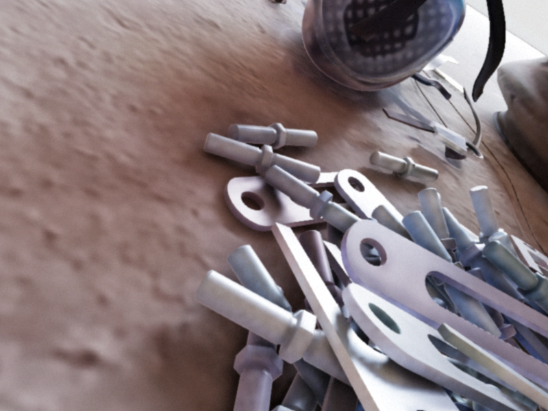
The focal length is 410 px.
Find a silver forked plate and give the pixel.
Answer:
[385, 383]

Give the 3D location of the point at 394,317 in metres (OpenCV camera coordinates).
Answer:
(0.030, 0.028, 0.102)

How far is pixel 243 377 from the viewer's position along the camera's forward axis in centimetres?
9.6

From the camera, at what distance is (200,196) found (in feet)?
0.486

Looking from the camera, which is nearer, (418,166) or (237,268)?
(237,268)

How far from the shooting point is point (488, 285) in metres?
0.141

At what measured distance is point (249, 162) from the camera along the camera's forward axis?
6.69 inches

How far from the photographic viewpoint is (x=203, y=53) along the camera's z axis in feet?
0.768

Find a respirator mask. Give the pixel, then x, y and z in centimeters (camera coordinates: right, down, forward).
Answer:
(364, 46), at (6.1, -10.8, 27.9)

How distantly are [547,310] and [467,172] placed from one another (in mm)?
165

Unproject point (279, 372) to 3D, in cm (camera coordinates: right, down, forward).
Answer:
(0.1, 4.1, 10.0)

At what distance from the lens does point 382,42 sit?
282 millimetres

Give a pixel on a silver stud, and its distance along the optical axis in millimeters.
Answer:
(230, 294), 90 millimeters

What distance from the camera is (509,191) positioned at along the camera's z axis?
1.078ft

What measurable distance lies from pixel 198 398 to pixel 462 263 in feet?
0.409

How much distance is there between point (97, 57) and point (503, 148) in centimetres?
39.2

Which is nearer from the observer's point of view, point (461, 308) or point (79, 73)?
point (461, 308)

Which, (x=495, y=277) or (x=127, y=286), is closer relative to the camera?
(x=127, y=286)

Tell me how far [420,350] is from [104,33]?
7.57 inches

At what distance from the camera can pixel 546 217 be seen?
1.073 ft
